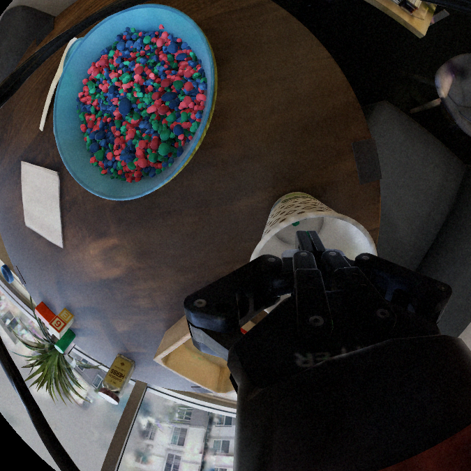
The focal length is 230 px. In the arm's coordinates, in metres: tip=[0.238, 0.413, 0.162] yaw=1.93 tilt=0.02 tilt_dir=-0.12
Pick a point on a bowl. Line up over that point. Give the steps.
Bowl: at (64, 105)
Going straight down, the gripper lands at: (294, 211)
Offset right in the image: about -0.234 m
Offset up in the image: about 0.127 m
Image right, in the arm's axes = (cos(yaw), sin(yaw)) = (cos(1.93), sin(1.93)) = (-0.352, 0.936)
Image up, in the arm's axes = (-sin(yaw), cos(yaw)) = (-0.936, -0.352)
Move = offset right * image right + offset up * image up = -0.234 * (-0.352, 0.936) + 0.127 * (-0.936, -0.352) = (-0.037, -0.264) m
Target = tip + move = (0.238, 0.413) + (-0.037, -0.264) = (0.201, 0.149) m
Length of the move = sqrt((-0.037)^2 + (-0.264)^2) = 0.267 m
Lined up before the move (within 0.02 m)? 0.267 >= 0.02, so no
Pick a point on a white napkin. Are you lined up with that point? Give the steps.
White napkin: at (36, 204)
Going straight down, the gripper lands at: (294, 211)
Offset right in the image: about -0.412 m
Offset up in the image: about 0.006 m
Image right, in the arm's axes = (cos(yaw), sin(yaw)) = (cos(1.93), sin(1.93)) = (-0.352, 0.936)
Image up, in the arm's axes = (-sin(yaw), cos(yaw)) = (-0.936, -0.352)
Move = offset right * image right + offset up * image up = -0.412 * (-0.352, 0.936) + 0.006 * (-0.936, -0.352) = (0.139, -0.388) m
Target = tip + move = (0.238, 0.413) + (0.139, -0.388) = (0.377, 0.025) m
Length of the move = sqrt(0.139^2 + (-0.388)^2) = 0.412 m
Lined up (within 0.02 m)? 0.412 >= 0.02, so no
